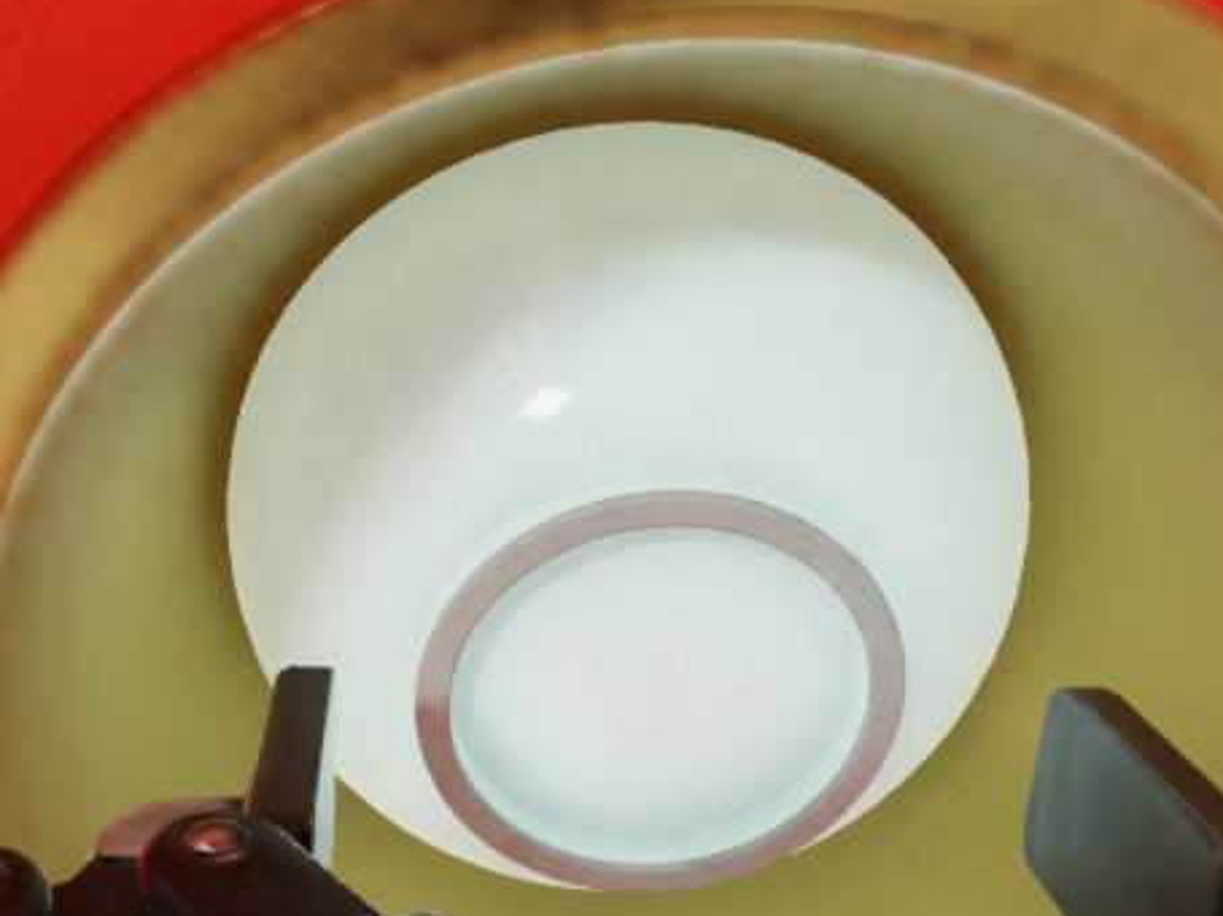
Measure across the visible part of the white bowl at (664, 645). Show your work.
True span ≈ 10.6 cm
Opposite edges: (404, 191), (859, 816)
Apparent span = sqrt((859 - 404)^2 + (816 - 191)^2) = 773 px
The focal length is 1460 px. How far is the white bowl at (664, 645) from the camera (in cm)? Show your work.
Distance from the camera = focal length * true span / apparent span = 1460 * 10.6 / 773 = 20.0 cm
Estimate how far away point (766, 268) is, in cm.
18.4
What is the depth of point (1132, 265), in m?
0.186
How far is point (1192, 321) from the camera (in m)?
0.183
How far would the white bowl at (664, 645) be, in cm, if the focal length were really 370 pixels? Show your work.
Distance from the camera = focal length * true span / apparent span = 370 * 10.6 / 773 = 5.1 cm
